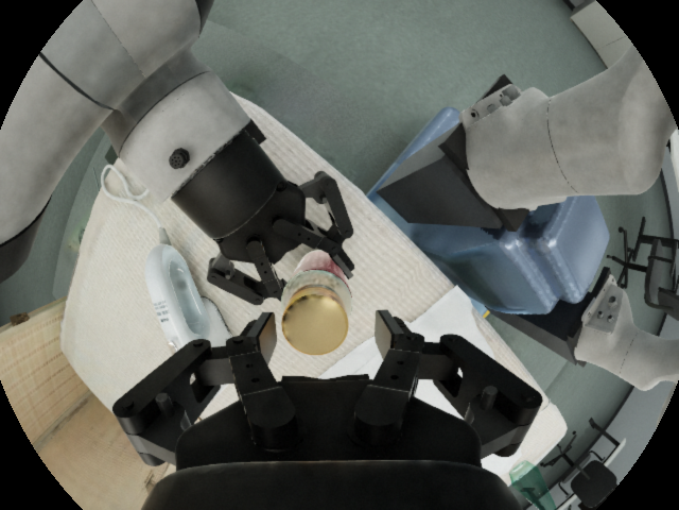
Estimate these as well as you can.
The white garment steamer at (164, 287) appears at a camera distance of 8.7 inches.
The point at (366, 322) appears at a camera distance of 12.7 inches.
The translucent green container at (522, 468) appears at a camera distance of 16.2 inches.
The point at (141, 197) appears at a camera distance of 9.9 inches.
